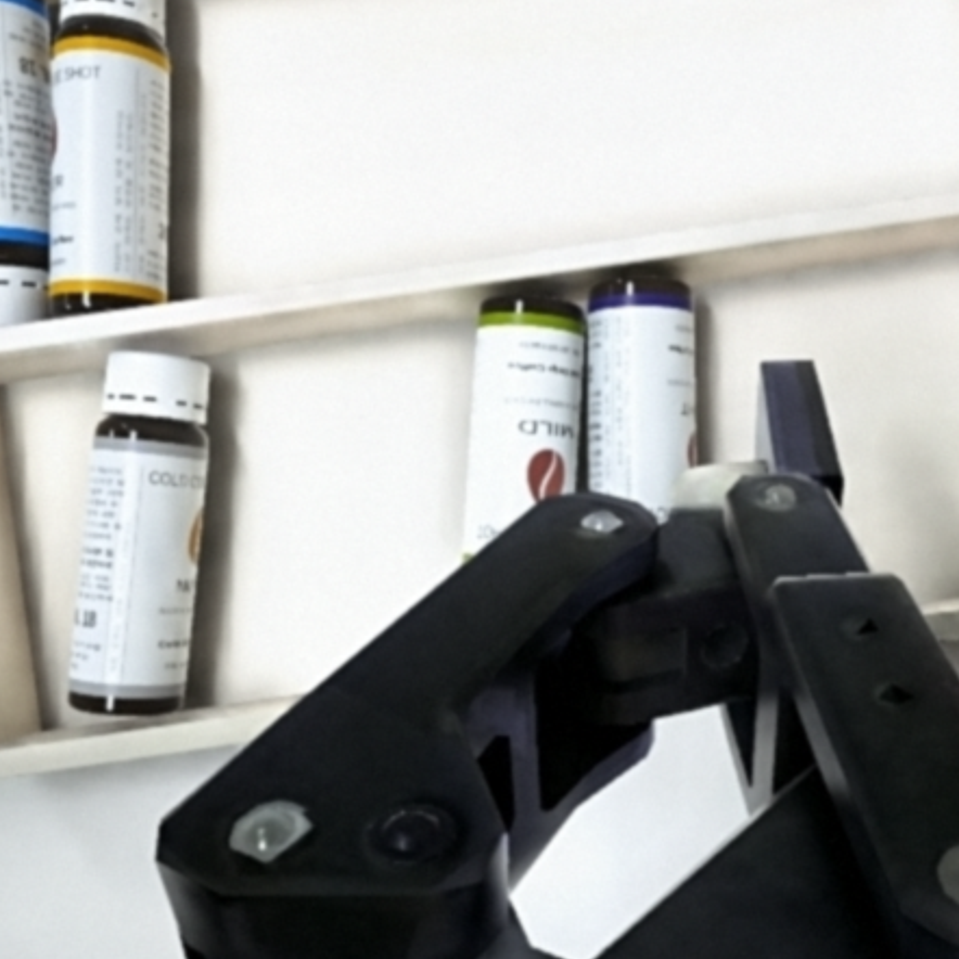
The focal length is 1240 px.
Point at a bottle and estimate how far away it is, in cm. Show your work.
Location: (129, 105)
Edges: (107, 312), (112, 19)
Apparent size = sqrt((112 - 107)**2 + (312 - 19)**2) = 293 px
Physical size ~ 6.3 cm
Depth = focal length * physical size / apparent size = 1240 * 6.3 / 293 = 26.7 cm
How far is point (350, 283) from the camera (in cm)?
26.6
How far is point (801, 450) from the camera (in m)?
0.141
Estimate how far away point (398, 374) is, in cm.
29.1
